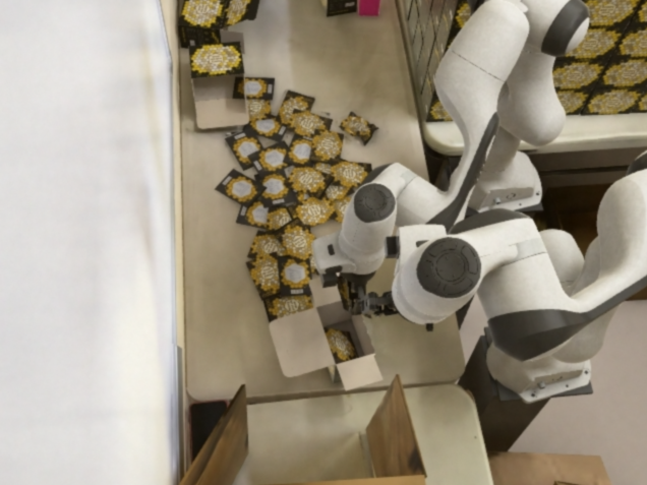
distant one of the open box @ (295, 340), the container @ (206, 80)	the container
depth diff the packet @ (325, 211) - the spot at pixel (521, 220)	1.0 m
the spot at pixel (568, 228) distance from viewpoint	2.6 m
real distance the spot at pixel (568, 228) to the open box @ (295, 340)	1.3 m
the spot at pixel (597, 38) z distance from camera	1.9 m
